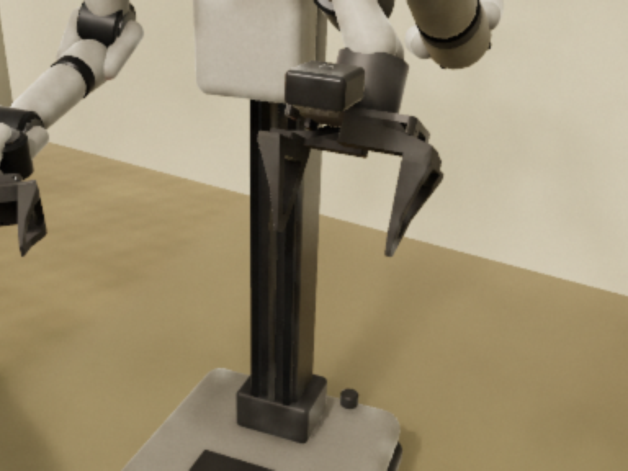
**Question:** distance from point (260, 458) to point (58, 64) (centimeters)? A rough figure will do. Don't use digits.
**Answer:** Eighty-one centimetres.

**Question:** distance from point (617, 67) to point (226, 429) (centimeters)? A rough figure will do. Don't use digits.
**Answer:** One hundred sixty-eight centimetres.

**Question:** distance from point (295, 368) to point (378, 10) (centimeters)? A rough figure will do. Don't use digits.
**Answer:** Ninety-two centimetres.

**Question:** Work out how far point (260, 458) is from the camera's viewpoint. [centimeters] A rough figure will do. Don't use digits.
**Answer:** One hundred thirty-one centimetres.

**Question:** What is the distance between the camera and point (226, 429) (centimeters)? A rough figure will do. Don't use digits.
**Answer:** One hundred thirty-nine centimetres.

**Question:** Camera-to-point (295, 368) range (centimeters)? A rough figure will do. Don't use digits.
**Answer:** One hundred thirty-one centimetres.

**Question:** How far back from the lens is point (58, 64) (centimeters)? A rough figure will do. Don't use digits.
**Answer:** Ninety-seven centimetres.

